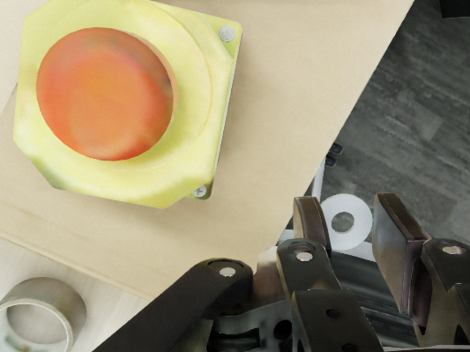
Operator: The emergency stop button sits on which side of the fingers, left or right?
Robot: left
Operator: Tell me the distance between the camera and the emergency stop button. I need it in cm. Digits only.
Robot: 16.6
